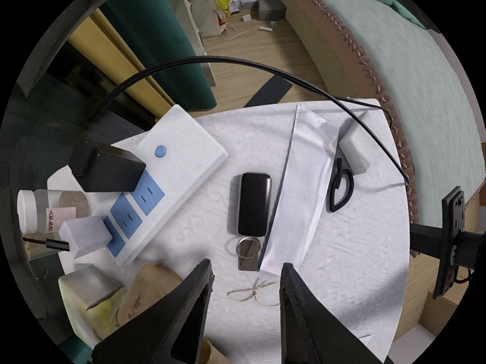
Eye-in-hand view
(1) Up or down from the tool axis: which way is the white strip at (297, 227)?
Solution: down
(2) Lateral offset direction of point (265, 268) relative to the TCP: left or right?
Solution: right
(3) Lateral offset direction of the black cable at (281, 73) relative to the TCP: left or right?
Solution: right
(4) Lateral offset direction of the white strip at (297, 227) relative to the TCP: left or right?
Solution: right
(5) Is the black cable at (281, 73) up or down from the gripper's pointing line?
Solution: up
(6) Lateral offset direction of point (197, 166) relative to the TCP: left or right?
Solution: left
